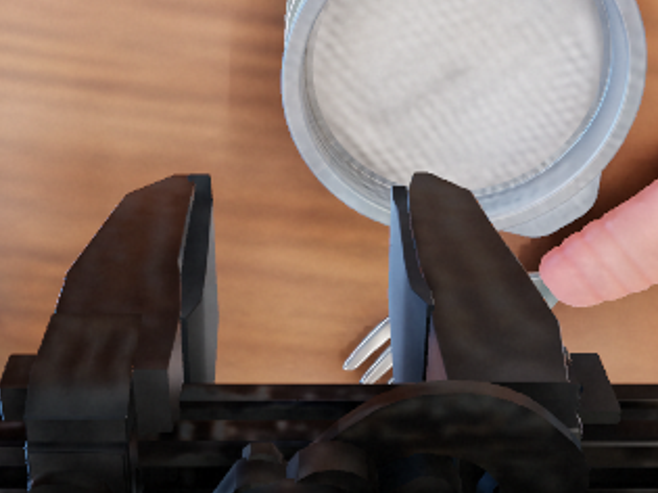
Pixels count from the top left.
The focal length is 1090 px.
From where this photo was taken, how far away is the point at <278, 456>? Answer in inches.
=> Approximately 4.4 inches
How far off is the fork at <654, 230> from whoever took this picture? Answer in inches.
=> Approximately 8.9 inches
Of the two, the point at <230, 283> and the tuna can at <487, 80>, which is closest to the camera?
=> The tuna can at <487, 80>
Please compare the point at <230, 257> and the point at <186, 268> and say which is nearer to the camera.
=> The point at <186, 268>
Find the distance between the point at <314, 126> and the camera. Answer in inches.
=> Approximately 8.0 inches
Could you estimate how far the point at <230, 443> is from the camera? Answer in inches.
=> Approximately 4.8 inches
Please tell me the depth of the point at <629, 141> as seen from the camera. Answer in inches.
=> Approximately 9.3 inches
